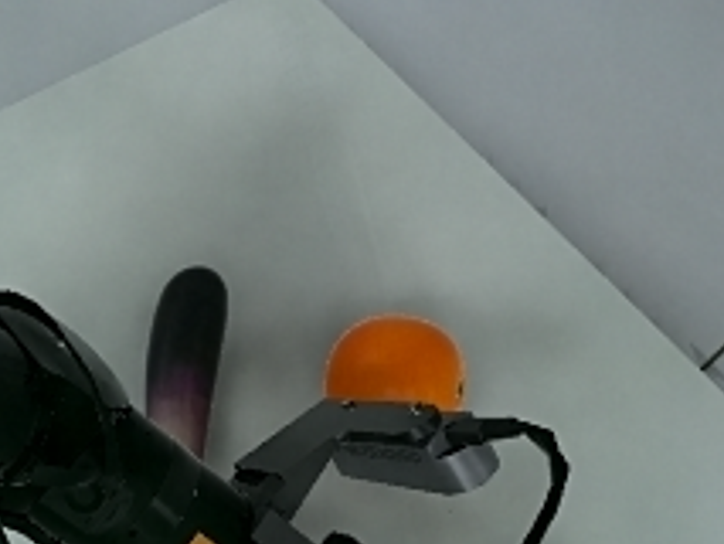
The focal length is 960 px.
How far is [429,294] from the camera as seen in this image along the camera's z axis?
2.079 ft

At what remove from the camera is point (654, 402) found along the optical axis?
24.23 inches

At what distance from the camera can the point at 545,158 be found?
66.4 cm

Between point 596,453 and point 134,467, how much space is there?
1.130 ft

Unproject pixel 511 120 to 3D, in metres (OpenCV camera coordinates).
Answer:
(0.092, -0.097, 0.672)

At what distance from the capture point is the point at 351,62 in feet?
2.410

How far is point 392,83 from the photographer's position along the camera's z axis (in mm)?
729

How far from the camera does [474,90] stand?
27.00 inches

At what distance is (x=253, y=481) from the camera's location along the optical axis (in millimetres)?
392

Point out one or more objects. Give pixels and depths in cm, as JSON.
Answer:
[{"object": "purple eggplant", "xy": [178, 362], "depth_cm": 53.1}]

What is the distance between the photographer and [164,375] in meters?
0.528

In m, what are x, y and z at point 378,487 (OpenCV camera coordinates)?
(0.007, 0.126, 0.556)
